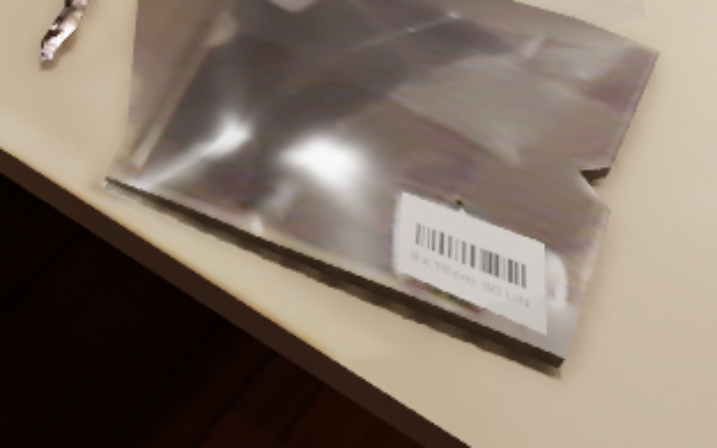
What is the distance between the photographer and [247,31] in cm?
42.3

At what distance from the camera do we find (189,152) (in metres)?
0.385

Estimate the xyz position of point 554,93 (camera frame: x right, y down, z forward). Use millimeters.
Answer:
(78, -53, 431)

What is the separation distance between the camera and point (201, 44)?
0.419 metres

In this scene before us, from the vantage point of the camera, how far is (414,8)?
45.1cm

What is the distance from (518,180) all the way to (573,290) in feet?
0.165

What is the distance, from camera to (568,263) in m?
0.380

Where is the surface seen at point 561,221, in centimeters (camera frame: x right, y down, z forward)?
(7.4, 0.0, 39.1)

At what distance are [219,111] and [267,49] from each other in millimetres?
39

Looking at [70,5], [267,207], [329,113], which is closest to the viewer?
[267,207]

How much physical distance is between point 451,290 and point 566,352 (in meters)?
0.044

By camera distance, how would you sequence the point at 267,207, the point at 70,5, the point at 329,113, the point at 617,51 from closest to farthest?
the point at 267,207, the point at 329,113, the point at 70,5, the point at 617,51

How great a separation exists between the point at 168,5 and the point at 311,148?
0.104m

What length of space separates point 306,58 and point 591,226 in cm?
13.0

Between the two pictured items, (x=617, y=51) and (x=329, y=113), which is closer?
(x=329, y=113)

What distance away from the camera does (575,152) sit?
0.414 meters

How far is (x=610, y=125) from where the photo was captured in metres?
0.426

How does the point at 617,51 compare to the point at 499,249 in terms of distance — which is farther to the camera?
the point at 617,51

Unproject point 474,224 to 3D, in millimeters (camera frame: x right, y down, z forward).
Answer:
(42, 0, 379)

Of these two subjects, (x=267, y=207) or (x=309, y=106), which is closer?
(x=267, y=207)

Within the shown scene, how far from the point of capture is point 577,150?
415 millimetres

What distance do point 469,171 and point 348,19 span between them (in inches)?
3.59

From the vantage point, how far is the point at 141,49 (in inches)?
16.51
